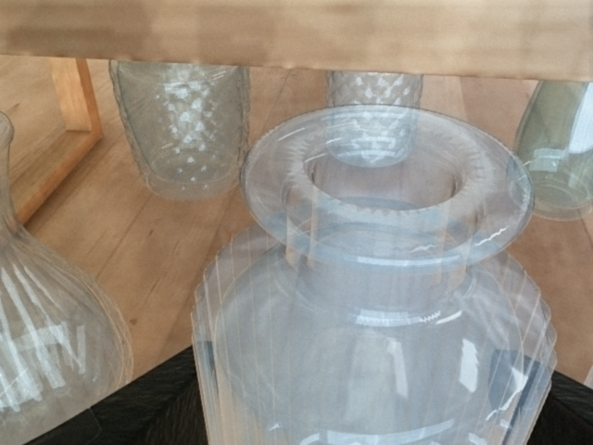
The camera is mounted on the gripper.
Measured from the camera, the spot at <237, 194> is 32.3 centimeters away.
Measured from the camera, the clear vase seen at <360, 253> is 5.8 centimeters away.
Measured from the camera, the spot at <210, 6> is 7.0 centimeters away.
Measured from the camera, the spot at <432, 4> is 6.6 centimeters away.
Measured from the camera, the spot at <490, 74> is 7.0 centimeters away.
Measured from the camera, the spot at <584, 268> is 27.0 centimeters away.
